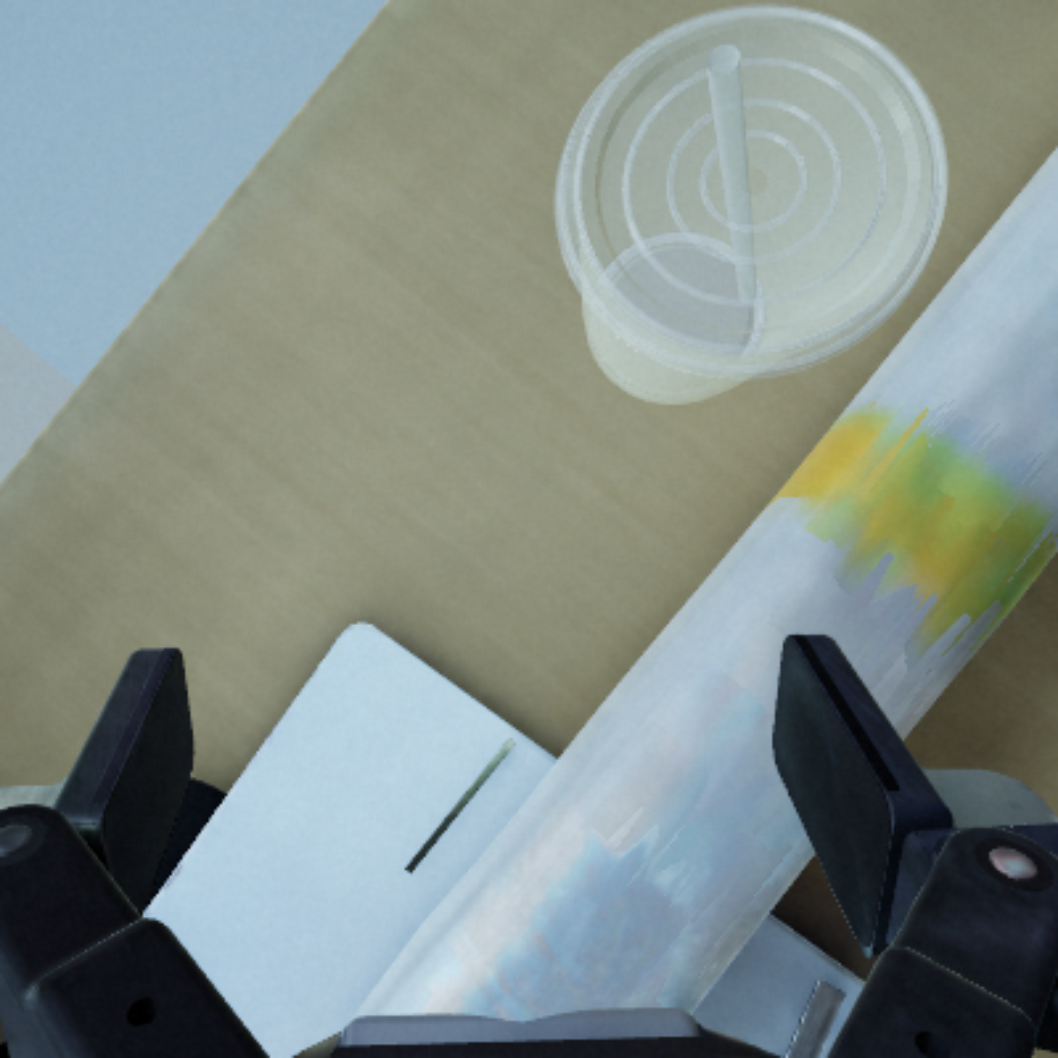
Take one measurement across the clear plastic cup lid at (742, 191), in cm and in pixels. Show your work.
True size ≈ 9.6 cm
Opposite edges: (555, 191), (946, 191)
Size in the image = 946 - 555 = 391 px
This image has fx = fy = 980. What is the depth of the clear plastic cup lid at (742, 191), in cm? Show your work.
Depth = focal length × true size / size in the image = 980 × 9.6 / 391 = 24.1 cm
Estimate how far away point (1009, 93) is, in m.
0.36
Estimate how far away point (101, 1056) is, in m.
0.07
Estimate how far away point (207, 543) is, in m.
0.37
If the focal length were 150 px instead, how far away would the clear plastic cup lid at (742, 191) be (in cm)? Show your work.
Depth = focal length × true size / size in the image = 150 × 9.6 / 391 = 3.7 cm
